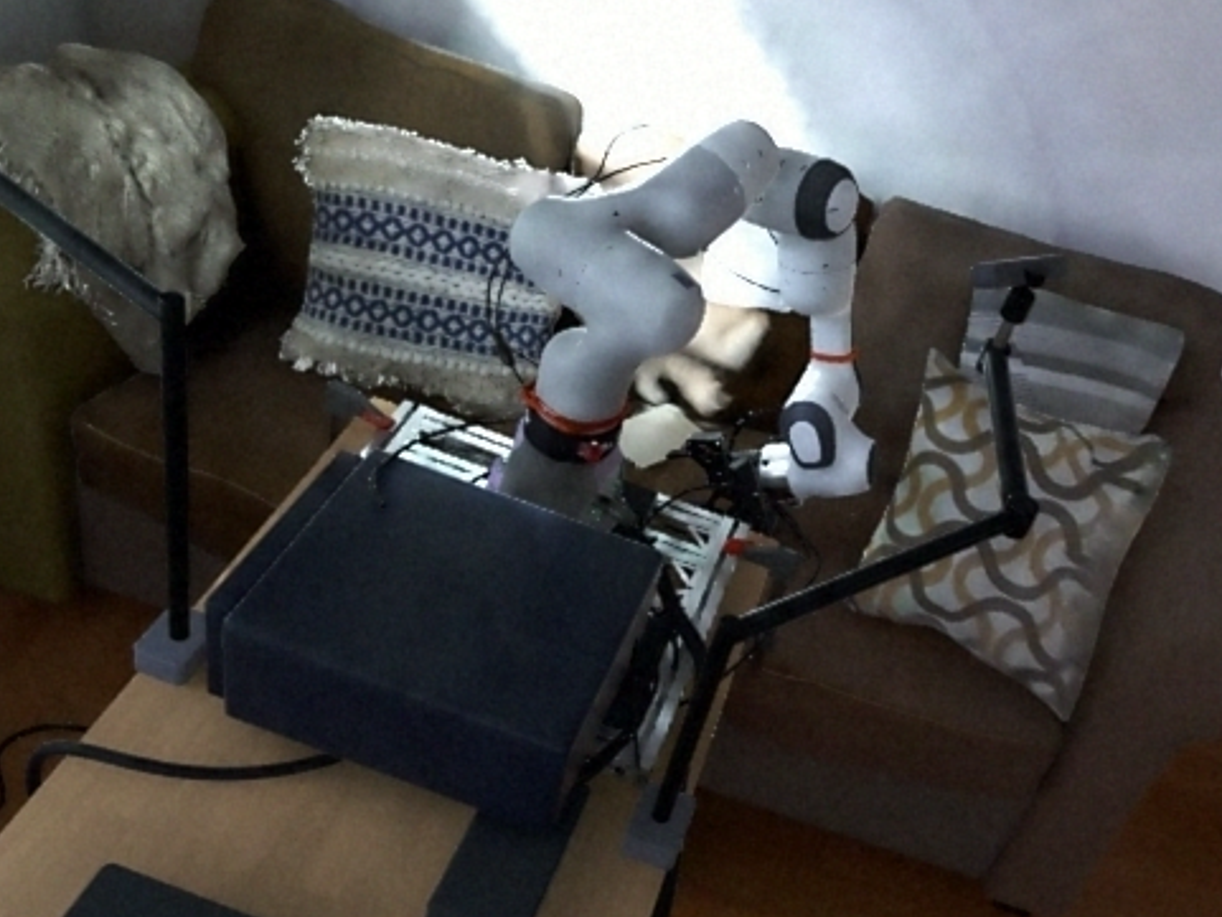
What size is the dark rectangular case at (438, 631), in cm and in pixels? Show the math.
Real size ≈ 40.3 cm
Opposite edges: (243, 558), (614, 697)
Size in the image = √((614 - 243)² + (697 - 558)²) = 396 px
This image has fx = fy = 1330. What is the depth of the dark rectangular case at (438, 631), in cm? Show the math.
Distance from the camera = focal length × real size / size in the image = 1330 × 40.3 / 396 = 135.4 cm
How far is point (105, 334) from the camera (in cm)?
212.1
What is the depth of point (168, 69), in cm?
224.9
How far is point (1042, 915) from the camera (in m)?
2.34
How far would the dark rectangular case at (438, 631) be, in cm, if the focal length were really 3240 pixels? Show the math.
Distance from the camera = focal length × real size / size in the image = 3240 × 40.3 / 396 = 329.7 cm
